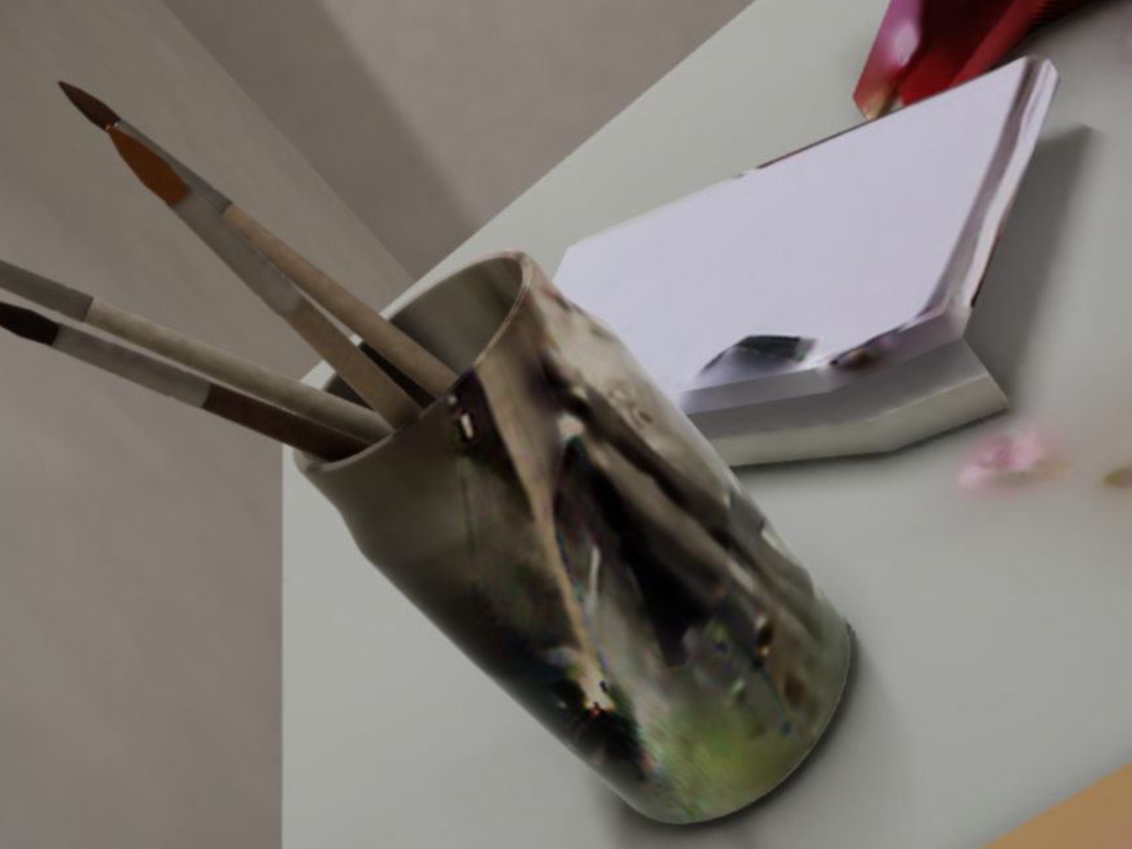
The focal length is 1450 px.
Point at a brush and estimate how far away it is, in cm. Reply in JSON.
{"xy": [94, 349], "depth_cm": 24.9}
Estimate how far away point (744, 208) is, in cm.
45.4
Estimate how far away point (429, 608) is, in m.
0.287
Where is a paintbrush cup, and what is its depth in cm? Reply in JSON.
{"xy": [608, 492], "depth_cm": 27.3}
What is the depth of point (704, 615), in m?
0.285
